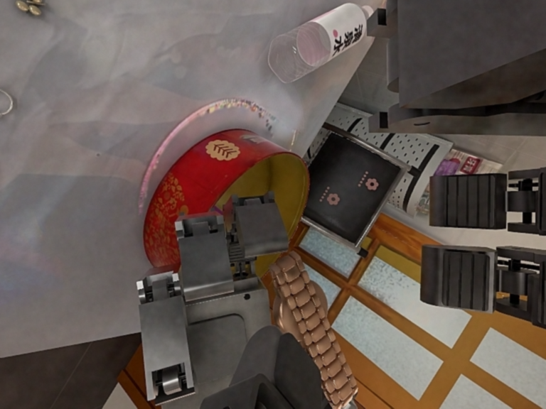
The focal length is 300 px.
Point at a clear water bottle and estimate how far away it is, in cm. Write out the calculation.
Location: (329, 35)
Edge pixels: (309, 21), (328, 60)
Size in pixels = sqrt((328 - 309)^2 + (60 - 21)^2) = 43 px
Real size: about 5.8 cm
Distance = focal length * real size / size in pixels = 300 * 5.8 / 43 = 40.5 cm
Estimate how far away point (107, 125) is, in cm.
29.7
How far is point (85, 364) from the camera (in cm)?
155.9
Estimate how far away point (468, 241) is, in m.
1.34
